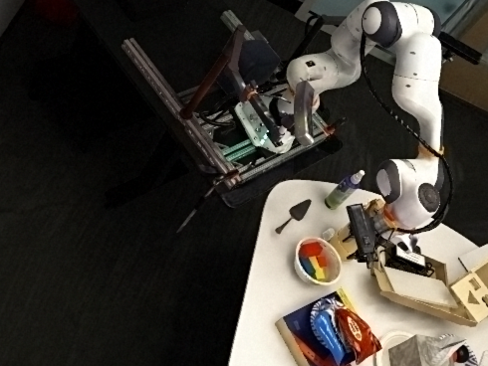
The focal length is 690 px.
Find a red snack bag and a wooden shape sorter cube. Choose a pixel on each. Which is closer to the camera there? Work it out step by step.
Red snack bag: pixel (357, 329), depth ≈ 182.8 cm
Wooden shape sorter cube: pixel (474, 283), depth ≈ 214.5 cm
Depths: 182.8 < 214.5
Closer to the camera: red snack bag
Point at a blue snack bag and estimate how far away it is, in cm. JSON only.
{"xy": [325, 322], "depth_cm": 179.9}
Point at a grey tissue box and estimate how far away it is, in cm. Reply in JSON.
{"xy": [411, 358], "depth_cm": 189.6}
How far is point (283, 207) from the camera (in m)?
2.171
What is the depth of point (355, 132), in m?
3.770
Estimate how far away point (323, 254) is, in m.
2.088
